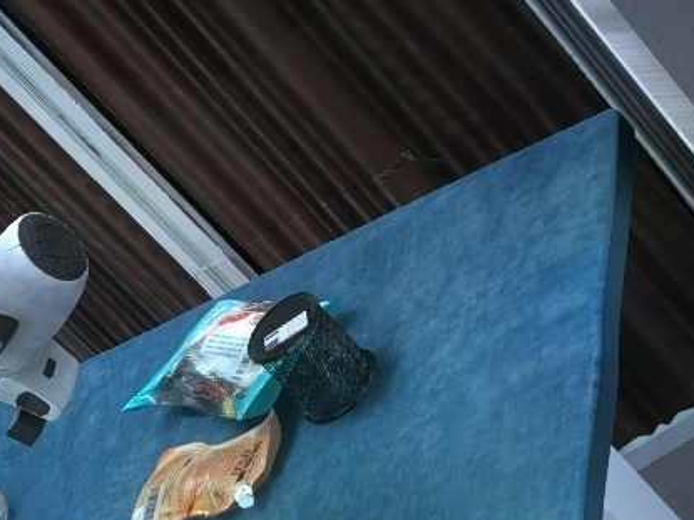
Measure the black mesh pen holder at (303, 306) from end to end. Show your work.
True size: about 12.6 cm
Edge pixels: (266, 312), (357, 404)
Size in the image = sqrt((357 - 266)^2 + (404 - 312)^2) = 129 px
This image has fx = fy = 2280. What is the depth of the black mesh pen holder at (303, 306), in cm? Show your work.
Distance = focal length * true size / size in the image = 2280 * 12.6 / 129 = 222.7 cm
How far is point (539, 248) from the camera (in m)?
2.109
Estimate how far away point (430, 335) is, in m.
2.129
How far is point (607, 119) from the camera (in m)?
2.177
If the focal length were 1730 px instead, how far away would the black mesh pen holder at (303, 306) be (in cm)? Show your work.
Distance = focal length * true size / size in the image = 1730 * 12.6 / 129 = 169.0 cm
